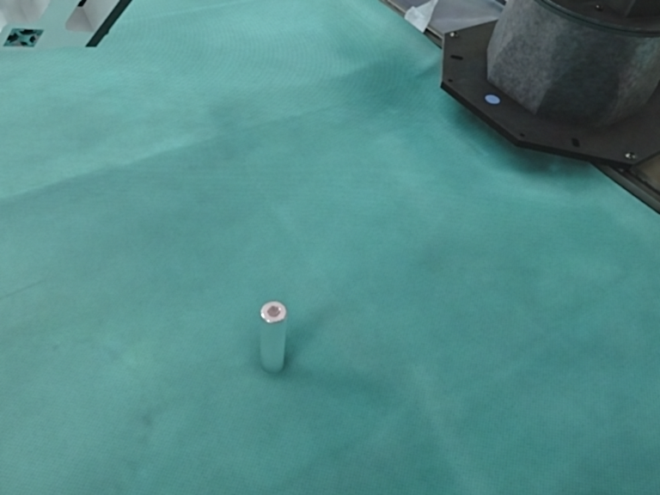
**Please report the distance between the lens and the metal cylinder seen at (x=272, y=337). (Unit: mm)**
About 247 mm.

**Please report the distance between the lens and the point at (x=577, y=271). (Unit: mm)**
About 345 mm.

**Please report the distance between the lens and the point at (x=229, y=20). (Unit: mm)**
About 516 mm.

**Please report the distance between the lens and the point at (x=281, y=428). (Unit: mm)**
About 257 mm.

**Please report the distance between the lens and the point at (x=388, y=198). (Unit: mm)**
About 373 mm.

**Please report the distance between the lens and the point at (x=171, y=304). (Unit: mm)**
About 297 mm.

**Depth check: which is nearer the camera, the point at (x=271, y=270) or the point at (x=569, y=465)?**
The point at (x=569, y=465).

